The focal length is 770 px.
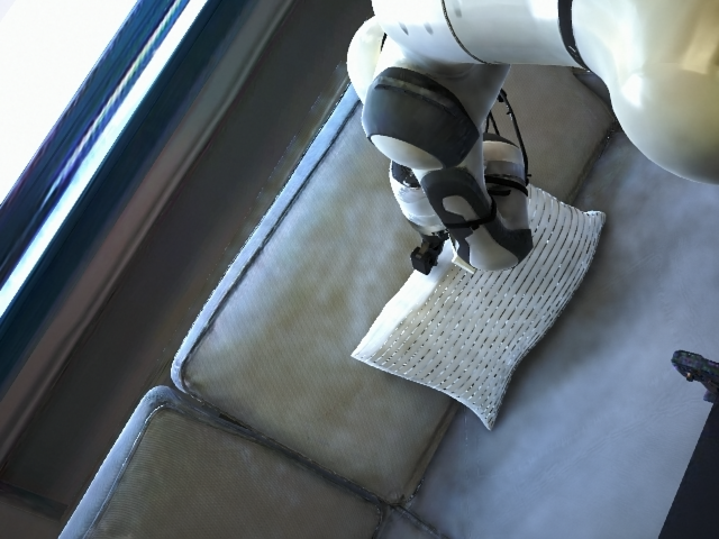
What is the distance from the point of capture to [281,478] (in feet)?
4.490

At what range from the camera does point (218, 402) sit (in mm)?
1375

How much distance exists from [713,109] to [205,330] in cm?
115.3

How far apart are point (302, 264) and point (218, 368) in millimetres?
238

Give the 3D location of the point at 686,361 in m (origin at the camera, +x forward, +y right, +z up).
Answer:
(0.699, 0.296, -0.083)

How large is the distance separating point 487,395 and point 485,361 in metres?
0.069

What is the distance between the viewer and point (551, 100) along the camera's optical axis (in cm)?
149.7

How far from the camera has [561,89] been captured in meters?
1.509

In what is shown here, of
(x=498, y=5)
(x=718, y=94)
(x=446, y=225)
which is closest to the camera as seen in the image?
(x=718, y=94)

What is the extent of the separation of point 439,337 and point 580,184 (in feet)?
1.584

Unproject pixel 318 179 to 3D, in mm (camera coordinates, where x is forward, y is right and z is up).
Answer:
(1433, -76, 167)

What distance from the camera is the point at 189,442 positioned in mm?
1336

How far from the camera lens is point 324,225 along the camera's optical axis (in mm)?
1411

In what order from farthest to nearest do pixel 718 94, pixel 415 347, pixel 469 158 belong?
1. pixel 415 347
2. pixel 469 158
3. pixel 718 94

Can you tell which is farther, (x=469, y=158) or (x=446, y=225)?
(x=446, y=225)

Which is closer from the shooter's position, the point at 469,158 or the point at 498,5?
the point at 498,5

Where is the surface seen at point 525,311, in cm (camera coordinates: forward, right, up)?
(130.7, 28.0, -7.1)

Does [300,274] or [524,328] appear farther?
[300,274]

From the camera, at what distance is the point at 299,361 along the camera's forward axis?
137.2 cm

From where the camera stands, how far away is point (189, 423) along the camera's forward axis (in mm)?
1350

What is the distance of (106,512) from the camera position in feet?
4.200

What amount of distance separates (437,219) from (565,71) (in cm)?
61.9

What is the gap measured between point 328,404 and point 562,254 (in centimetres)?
48.5
